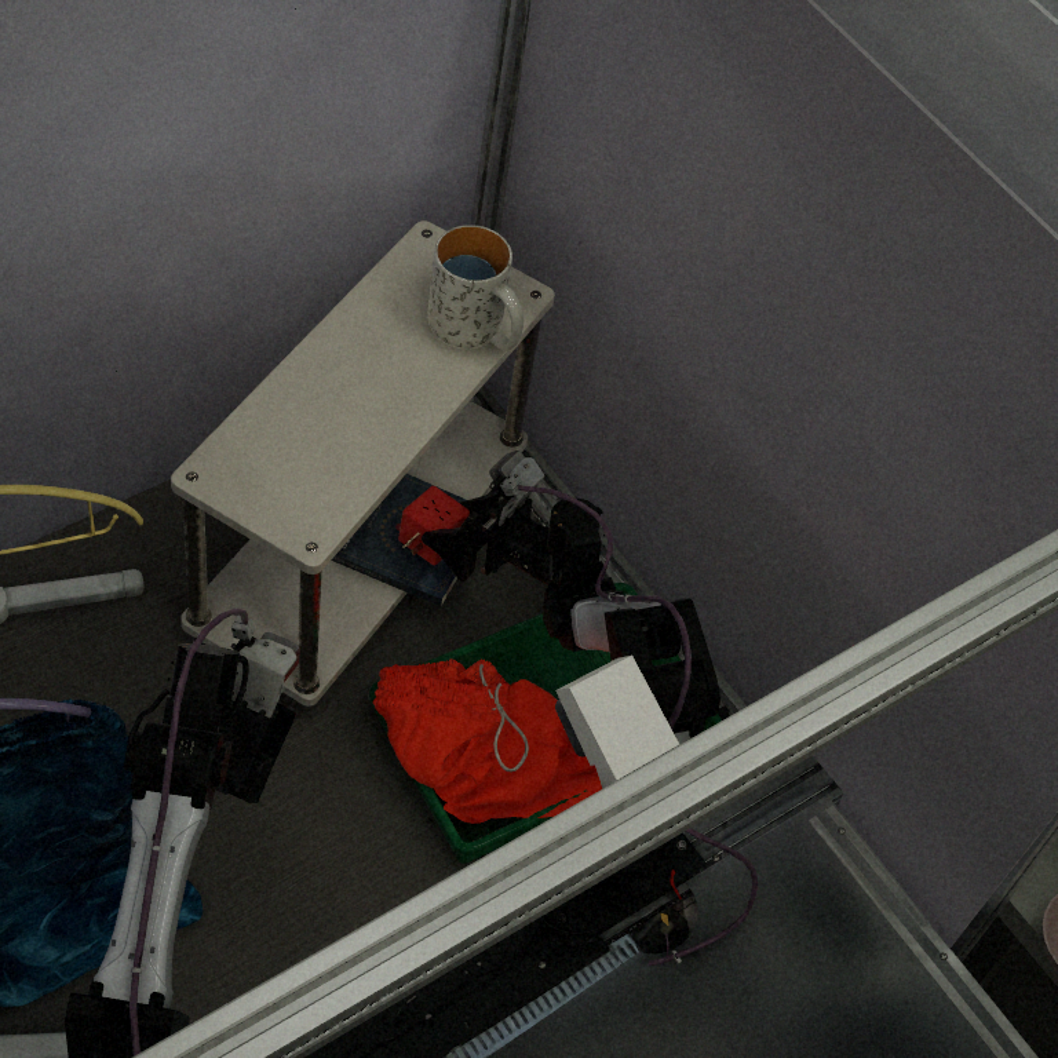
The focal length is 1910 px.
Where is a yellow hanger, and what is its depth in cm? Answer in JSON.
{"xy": [76, 496], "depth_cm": 194.8}
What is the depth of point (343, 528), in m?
2.070
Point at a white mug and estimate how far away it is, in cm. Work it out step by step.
Position in the image: (452, 307)
Edge pixels: (475, 225), (475, 348)
Apparent span = 348 − 225 = 123 px
Actual span ≈ 14.2 cm
Distance = focal length × actual span / apparent span = 1910 × 14.2 / 123 = 220.5 cm
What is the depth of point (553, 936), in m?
2.197
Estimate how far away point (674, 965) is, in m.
2.195
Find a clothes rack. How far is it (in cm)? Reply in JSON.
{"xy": [81, 587], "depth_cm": 237.4}
